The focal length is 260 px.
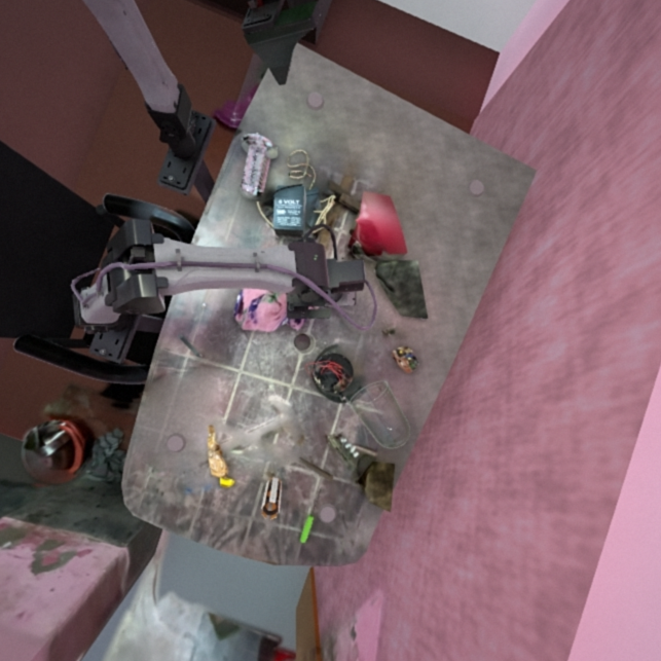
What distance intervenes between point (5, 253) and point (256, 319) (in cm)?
66.4

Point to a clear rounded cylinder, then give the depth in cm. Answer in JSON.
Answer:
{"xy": [373, 411], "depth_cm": 60.7}

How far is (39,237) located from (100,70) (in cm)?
144.4

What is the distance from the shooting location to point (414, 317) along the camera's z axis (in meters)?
0.726

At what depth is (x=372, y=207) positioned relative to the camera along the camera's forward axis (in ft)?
2.067

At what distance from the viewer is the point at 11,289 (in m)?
0.651

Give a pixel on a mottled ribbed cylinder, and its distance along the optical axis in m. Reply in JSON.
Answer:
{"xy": [263, 154], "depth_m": 0.676}

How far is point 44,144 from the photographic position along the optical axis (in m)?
1.342

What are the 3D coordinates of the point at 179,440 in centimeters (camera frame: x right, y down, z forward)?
(-38.6, 28.1, 62.9)

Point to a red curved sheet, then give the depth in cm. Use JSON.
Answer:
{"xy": [376, 246], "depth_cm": 66.0}

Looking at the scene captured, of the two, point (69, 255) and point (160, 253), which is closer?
point (160, 253)

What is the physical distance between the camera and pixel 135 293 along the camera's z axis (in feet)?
0.937

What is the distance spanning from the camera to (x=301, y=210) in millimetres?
645

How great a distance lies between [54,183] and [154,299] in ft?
2.496

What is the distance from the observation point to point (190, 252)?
319mm

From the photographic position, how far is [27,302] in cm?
70.0

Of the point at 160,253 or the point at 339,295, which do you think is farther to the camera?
the point at 339,295

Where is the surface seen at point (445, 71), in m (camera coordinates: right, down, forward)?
(0.669, -1.531, 1.696)

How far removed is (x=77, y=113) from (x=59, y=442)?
173.1cm

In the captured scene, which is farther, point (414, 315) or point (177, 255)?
point (414, 315)
